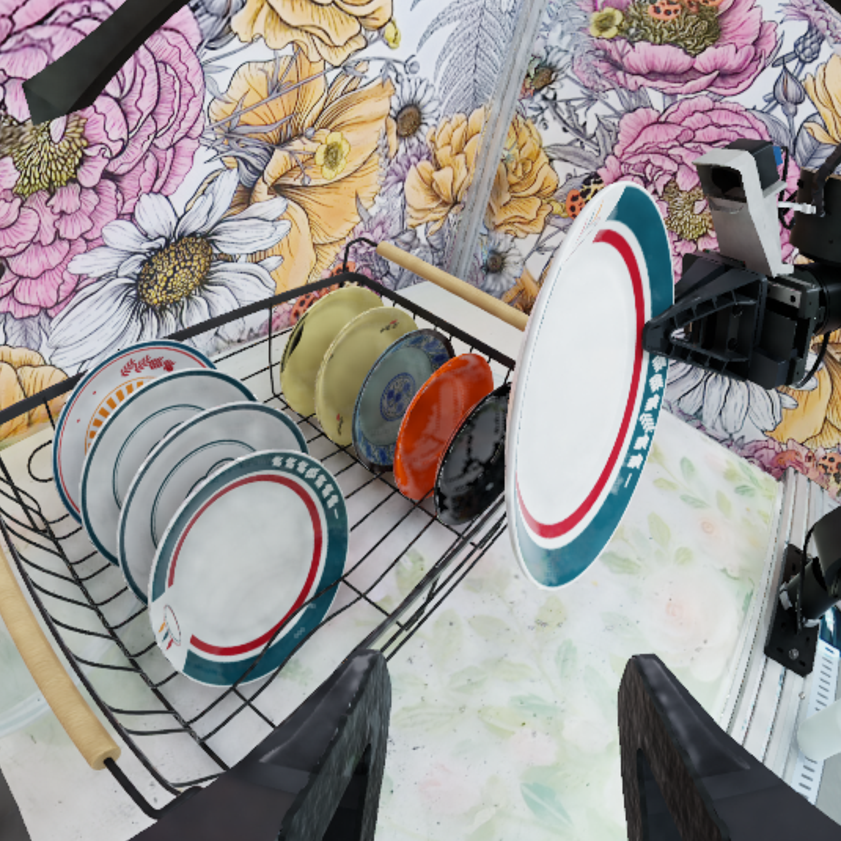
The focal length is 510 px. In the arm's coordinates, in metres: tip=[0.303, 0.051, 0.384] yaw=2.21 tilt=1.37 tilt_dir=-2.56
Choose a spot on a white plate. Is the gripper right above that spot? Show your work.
White plate: pixel (576, 348)
Where the gripper would land: (380, 807)
Error right in the picture ≈ 0.028 m
Error up in the picture ≈ 0.135 m
Picture right, in the arm's axes = (cos(yaw), sin(yaw)) = (cos(2.21), sin(2.21)) = (-0.597, 0.803)
Picture up, in the arm's axes = (-sin(yaw), cos(yaw)) = (-0.803, -0.597)
Move = error right × picture right + error up × picture up = 0.028 × (-0.597, 0.803) + 0.135 × (-0.803, -0.597) = (-0.125, -0.058) m
Target = tip + move = (0.303, 0.051) + (-0.125, -0.058) = (0.178, -0.007) m
Length of the move = √((-0.125)² + (-0.058)²) = 0.138 m
Lined up (within 0.02 m)? 0.138 ≥ 0.02, so no
